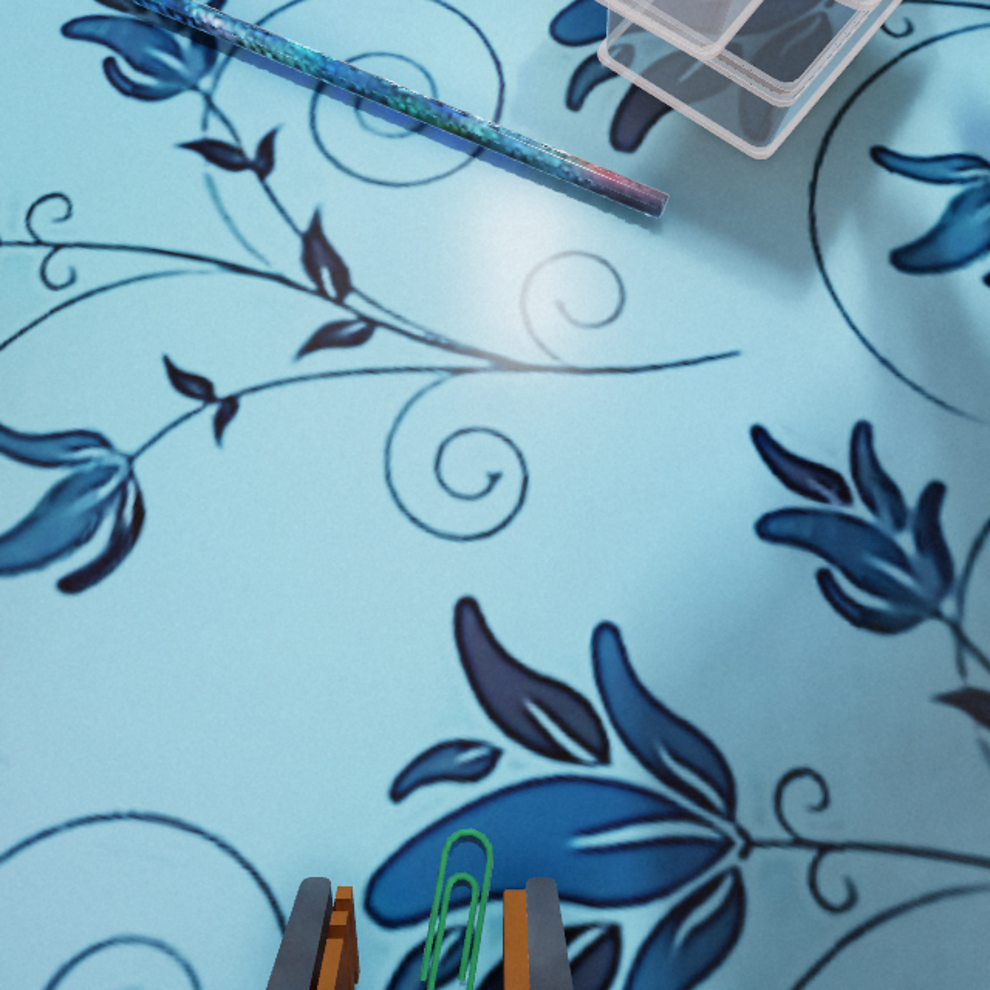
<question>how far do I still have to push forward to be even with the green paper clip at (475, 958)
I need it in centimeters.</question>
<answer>0.6 cm.</answer>
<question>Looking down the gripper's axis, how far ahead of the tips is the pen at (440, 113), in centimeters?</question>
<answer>10.6 cm.</answer>
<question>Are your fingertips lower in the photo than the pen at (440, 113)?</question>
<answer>Yes.</answer>
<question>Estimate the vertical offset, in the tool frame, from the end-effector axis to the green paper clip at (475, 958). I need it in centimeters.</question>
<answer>1.5 cm down.</answer>
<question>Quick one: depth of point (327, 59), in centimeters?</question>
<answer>18.3 cm.</answer>
